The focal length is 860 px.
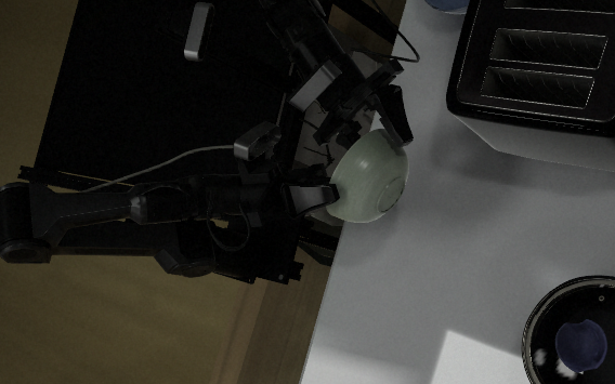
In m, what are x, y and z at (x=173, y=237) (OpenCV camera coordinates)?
(-0.203, 0.069, 1.298)

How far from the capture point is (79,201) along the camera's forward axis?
1.141 m

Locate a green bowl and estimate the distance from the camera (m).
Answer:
(376,185), 1.063 m

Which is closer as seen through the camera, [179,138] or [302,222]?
[302,222]

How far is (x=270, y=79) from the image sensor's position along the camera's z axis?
1488 millimetres

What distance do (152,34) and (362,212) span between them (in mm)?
890

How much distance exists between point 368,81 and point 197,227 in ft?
1.334

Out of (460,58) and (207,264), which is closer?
(460,58)

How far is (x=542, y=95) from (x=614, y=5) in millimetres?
139

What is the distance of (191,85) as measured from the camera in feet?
5.536

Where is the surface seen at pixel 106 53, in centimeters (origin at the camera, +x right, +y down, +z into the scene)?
(-44.0, -30.4, 187.5)

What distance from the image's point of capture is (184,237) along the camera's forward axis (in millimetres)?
1310

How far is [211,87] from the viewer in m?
1.652

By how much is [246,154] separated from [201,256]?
0.891ft

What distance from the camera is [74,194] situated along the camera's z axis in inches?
45.12

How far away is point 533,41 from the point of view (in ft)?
3.456

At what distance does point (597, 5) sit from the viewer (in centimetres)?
107.7

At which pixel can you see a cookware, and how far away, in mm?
[601,369], 944 mm

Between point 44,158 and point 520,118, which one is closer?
point 520,118
